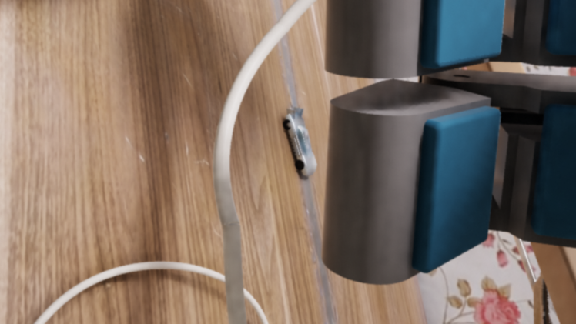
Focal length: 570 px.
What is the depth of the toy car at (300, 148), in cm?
59.5
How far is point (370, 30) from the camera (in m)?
0.073
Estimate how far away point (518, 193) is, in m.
0.097
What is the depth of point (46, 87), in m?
0.369
